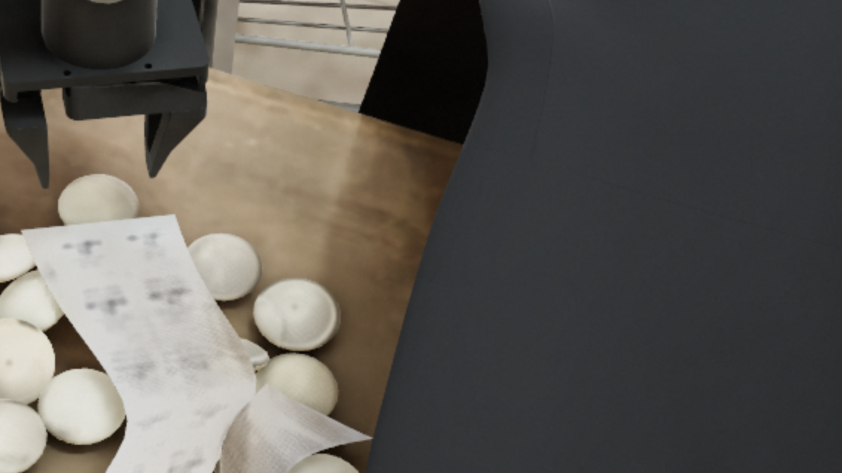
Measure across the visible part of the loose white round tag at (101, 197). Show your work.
Physical size ≈ 4.3 cm
Endpoints: (58, 202), (135, 194)
Apparent size = √((135 − 58)² + (202 − 194)²) = 77 px
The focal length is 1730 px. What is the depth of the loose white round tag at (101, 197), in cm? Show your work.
Depth = focal length × physical size / apparent size = 1730 × 4.3 / 77 = 96.6 cm
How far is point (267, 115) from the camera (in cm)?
104.3
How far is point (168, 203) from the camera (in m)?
0.994
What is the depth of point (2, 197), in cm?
98.4
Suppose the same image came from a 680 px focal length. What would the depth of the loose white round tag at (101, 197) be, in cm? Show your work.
Depth = focal length × physical size / apparent size = 680 × 4.3 / 77 = 38.0 cm
